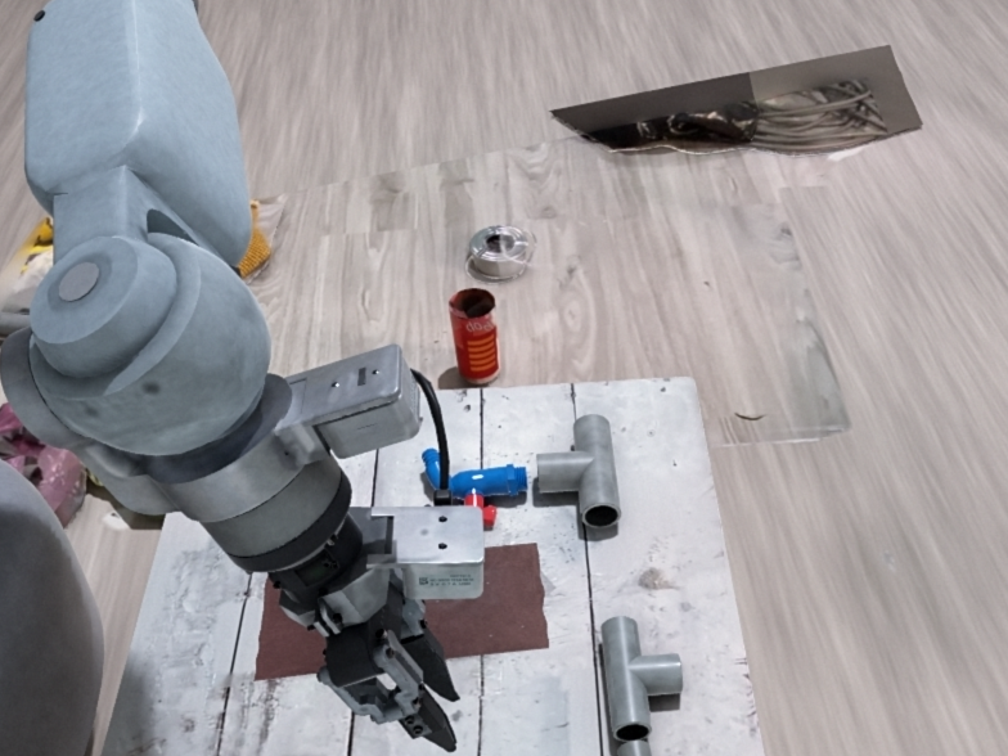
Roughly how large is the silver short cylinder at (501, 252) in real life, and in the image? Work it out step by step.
True size ~ 7.6 cm
Opposite edges: (470, 252), (525, 252)
Apparent size = 525 - 470 = 55 px
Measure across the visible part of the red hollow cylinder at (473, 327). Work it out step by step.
True size ~ 12.3 cm
Opposite edges: (470, 288), (478, 384)
Apparent size = sqrt((478 - 470)**2 + (384 - 288)**2) = 96 px
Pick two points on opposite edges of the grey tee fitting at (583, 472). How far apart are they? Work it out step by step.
True size ~ 6.4 cm
Opposite edges: (537, 478), (615, 468)
Apparent size = sqrt((615 - 537)**2 + (478 - 468)**2) = 79 px
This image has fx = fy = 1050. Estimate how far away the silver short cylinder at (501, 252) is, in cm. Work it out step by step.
Depth = focal length * true size / apparent size = 1050 * 7.6 / 55 = 145.1 cm
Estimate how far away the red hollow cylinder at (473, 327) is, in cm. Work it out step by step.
Depth = focal length * true size / apparent size = 1050 * 12.3 / 96 = 134.5 cm
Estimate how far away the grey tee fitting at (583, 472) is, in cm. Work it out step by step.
Depth = focal length * true size / apparent size = 1050 * 6.4 / 79 = 85.1 cm
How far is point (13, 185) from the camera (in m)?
1.688
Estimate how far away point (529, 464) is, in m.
0.888
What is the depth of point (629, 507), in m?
0.853
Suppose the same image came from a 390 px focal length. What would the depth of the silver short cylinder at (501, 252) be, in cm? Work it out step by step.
Depth = focal length * true size / apparent size = 390 * 7.6 / 55 = 53.9 cm
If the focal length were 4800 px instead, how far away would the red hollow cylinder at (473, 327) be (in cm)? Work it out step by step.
Depth = focal length * true size / apparent size = 4800 * 12.3 / 96 = 615.0 cm
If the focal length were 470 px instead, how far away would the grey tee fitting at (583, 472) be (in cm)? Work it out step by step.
Depth = focal length * true size / apparent size = 470 * 6.4 / 79 = 38.1 cm
